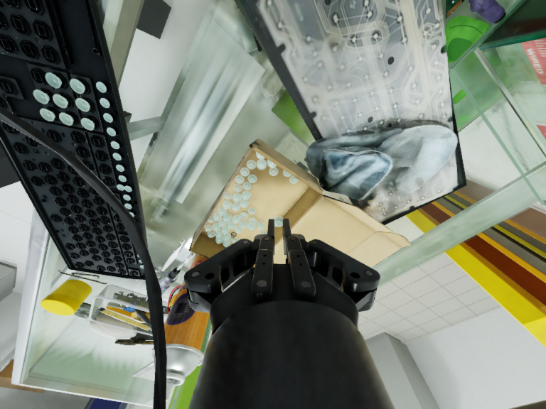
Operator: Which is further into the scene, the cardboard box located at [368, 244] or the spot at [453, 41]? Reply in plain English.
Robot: The cardboard box located at [368, 244] is farther.
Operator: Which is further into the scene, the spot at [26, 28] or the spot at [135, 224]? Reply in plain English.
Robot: The spot at [26, 28] is farther.
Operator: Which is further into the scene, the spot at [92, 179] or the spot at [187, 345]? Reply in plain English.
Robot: The spot at [187, 345] is farther.
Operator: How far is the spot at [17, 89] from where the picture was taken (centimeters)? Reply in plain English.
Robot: It's 20.2 cm away.
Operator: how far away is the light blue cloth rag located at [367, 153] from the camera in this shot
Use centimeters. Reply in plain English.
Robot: Somewhere near 21.9 cm.
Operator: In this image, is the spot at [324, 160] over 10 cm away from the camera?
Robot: Yes
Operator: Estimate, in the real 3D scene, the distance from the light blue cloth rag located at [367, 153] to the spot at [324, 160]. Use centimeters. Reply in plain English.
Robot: Roughly 5.0 cm in a straight line.
